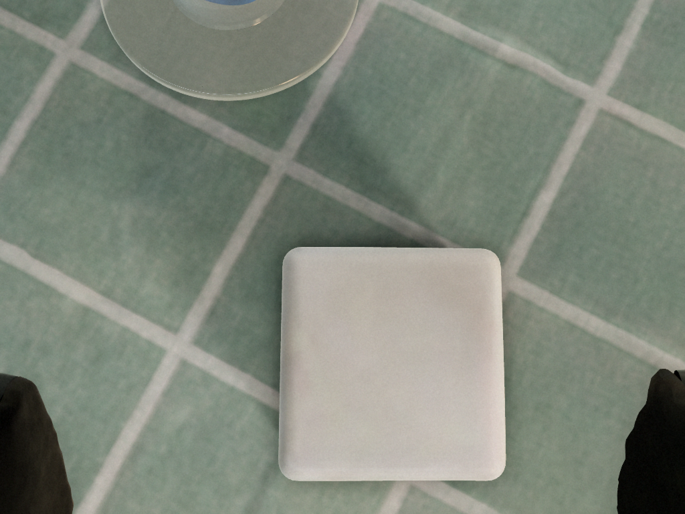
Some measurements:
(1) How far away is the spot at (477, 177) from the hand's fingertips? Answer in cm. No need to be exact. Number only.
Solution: 7
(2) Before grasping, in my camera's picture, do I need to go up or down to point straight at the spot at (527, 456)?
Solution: down
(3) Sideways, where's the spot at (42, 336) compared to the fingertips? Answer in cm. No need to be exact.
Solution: left: 6
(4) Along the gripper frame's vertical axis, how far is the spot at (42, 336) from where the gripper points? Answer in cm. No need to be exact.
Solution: down: 2
